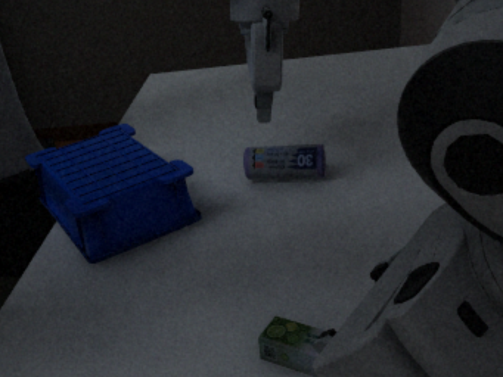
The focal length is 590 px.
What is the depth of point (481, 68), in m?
0.24
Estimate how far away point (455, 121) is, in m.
0.26
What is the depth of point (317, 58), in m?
1.30
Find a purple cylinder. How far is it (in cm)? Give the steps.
Pixel: (288, 156)
Edges: (243, 163), (325, 160)
Size in pixels = sqrt((325 - 243)^2 + (163 - 160)^2) = 82 px
Actual size: about 11.4 cm
Depth = focal length * actual size / size in pixels = 590 * 11.4 / 82 = 82.0 cm
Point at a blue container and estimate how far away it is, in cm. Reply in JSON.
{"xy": [87, 178], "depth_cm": 77.8}
